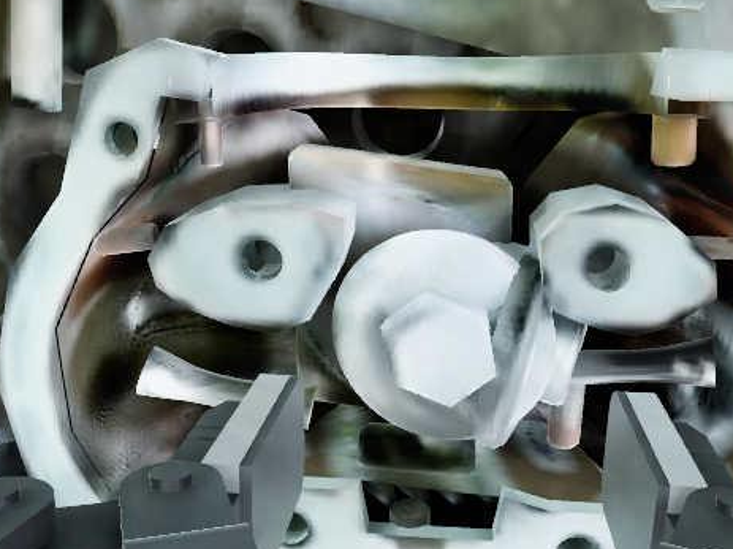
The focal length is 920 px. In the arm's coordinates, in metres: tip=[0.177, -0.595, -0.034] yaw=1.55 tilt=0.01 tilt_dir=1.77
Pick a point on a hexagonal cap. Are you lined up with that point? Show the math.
Hexagonal cap: at (431, 282)
Where the gripper would land: (455, 411)
Gap right in the picture ≈ -0.005 m
Gap up in the picture ≈ 0.024 m
Picture right, in the arm's axes = (cos(yaw), sin(yaw)) = (cos(1.55), sin(1.55)) = (0.021, 1.000)
Picture up, in the arm's axes = (-sin(yaw), cos(yaw)) = (-1.000, 0.021)
Move = gap right × picture right + gap up × picture up = -0.005 × (0.021, 1.000) + 0.024 × (-1.000, 0.021) = (-0.024, -0.004) m
New position = tip + move = (0.177, -0.595) + (-0.024, -0.004) = (0.153, -0.599) m
Distance to move = √((-0.024)² + (-0.004)²) = 0.024 m
Lined up (within 0.02 m)? 0.024 ≥ 0.02, so no
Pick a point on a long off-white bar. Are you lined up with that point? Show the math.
Long off-white bar: at (27, 49)
Where the gripper would land: (455, 411)
Gap right in the picture ≈ -0.091 m
Gap up in the picture ≈ 0.058 m
Picture right, in the arm's axes = (cos(yaw), sin(yaw)) = (cos(1.55), sin(1.55)) = (0.021, 1.000)
Picture up, in the arm's axes = (-sin(yaw), cos(yaw)) = (-1.000, 0.021)
Move = gap right × picture right + gap up × picture up = -0.091 × (0.021, 1.000) + 0.058 × (-1.000, 0.021) = (-0.060, -0.090) m
New position = tip + move = (0.177, -0.595) + (-0.060, -0.090) = (0.117, -0.685) m
Distance to move = √((-0.060)² + (-0.090)²) = 0.108 m
Lined up (within 0.02 m)? 0.108 ≥ 0.02, so no
